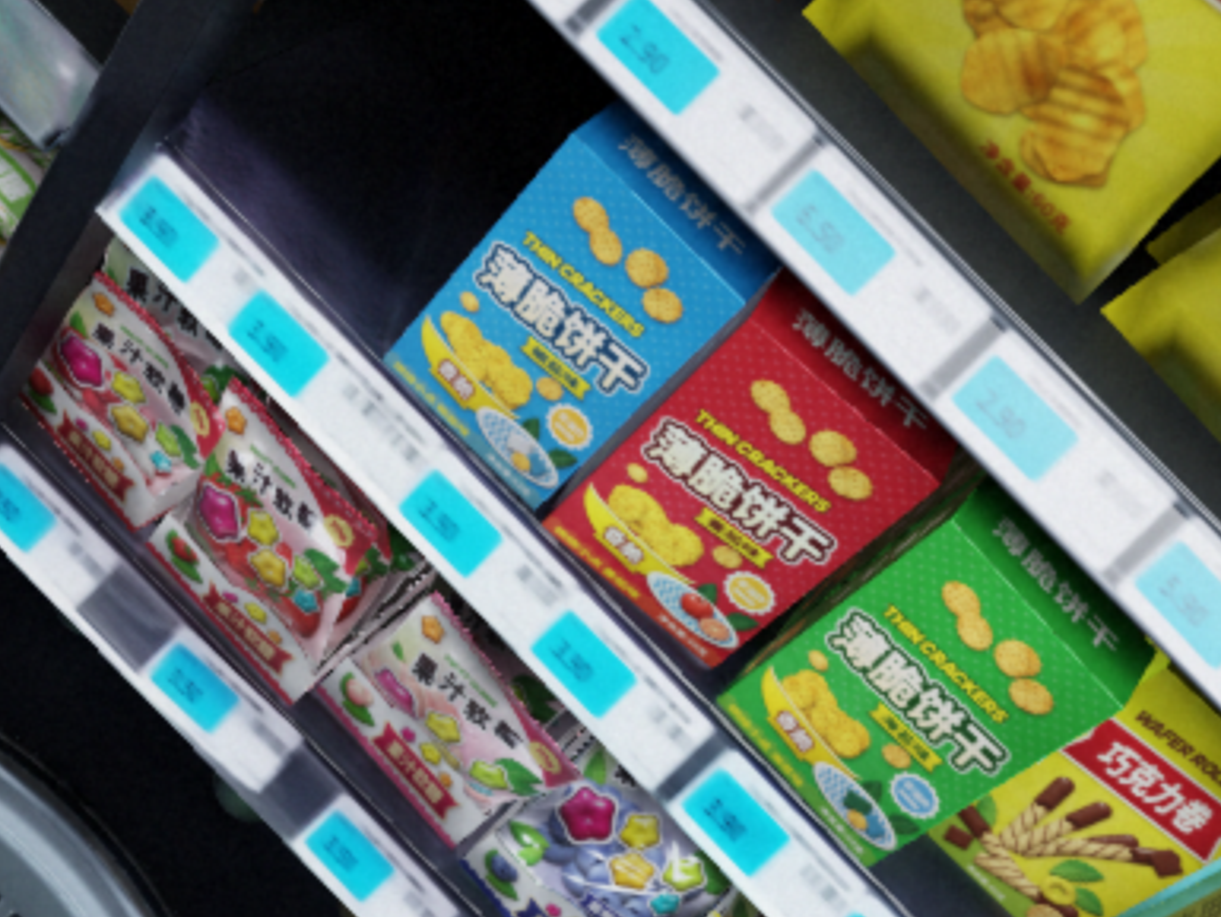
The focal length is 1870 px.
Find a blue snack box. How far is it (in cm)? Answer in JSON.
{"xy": [556, 328], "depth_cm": 72.4}
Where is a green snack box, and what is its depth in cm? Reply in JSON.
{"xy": [940, 610], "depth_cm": 69.5}
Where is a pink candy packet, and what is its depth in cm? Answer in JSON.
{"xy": [474, 696], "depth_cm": 85.3}
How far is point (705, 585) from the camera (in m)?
0.76
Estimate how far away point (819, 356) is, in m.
0.69
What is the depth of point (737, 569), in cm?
74.5
